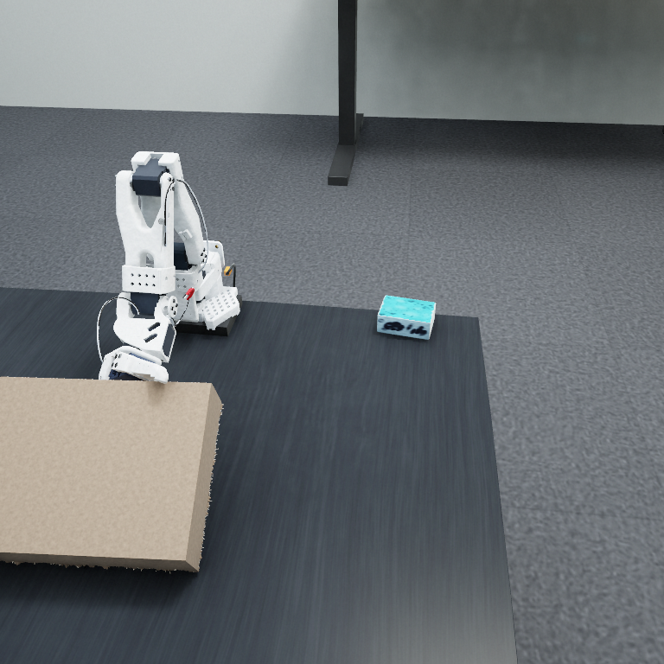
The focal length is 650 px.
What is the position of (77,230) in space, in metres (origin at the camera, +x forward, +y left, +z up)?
(2.061, 0.809, 0.323)

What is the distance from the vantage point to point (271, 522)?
0.647m

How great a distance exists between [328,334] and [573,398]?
775 mm

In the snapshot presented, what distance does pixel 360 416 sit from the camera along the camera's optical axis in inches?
30.03

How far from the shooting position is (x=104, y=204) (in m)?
2.203

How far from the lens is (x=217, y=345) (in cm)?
87.1

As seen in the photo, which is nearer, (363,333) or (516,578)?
(363,333)

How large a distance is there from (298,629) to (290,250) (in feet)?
4.850

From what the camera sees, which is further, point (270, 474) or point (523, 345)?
point (523, 345)

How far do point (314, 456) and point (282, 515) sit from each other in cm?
8.3

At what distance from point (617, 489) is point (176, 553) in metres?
0.957

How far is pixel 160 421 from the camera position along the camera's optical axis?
618mm

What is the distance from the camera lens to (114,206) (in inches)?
86.29

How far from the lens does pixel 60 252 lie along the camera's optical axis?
195.1cm

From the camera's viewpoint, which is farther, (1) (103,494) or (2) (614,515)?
(2) (614,515)

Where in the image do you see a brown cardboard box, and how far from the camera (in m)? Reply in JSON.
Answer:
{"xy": [156, 450], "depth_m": 0.605}

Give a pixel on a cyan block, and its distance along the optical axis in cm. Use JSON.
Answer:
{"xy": [413, 314], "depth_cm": 87.0}

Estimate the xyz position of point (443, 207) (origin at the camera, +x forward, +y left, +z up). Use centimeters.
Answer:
(215.2, -37.2, 41.2)

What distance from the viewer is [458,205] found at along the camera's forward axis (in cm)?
216.6
